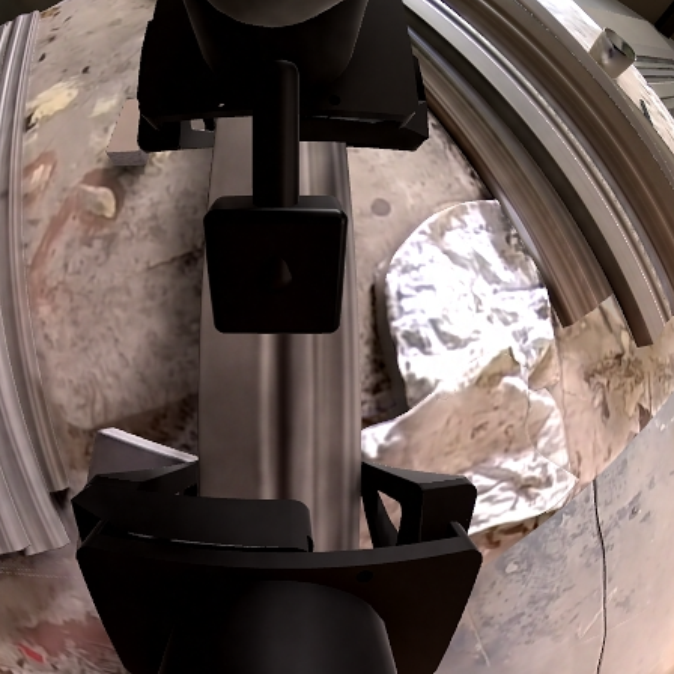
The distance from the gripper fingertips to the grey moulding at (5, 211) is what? Approximately 11.9in.
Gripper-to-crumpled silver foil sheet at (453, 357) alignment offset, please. Needs 4.3in right and 1.9in up to point at the crumpled silver foil sheet.
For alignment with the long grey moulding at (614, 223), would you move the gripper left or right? Right.
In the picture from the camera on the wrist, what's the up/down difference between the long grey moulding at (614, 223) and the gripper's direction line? About 5.9in up.
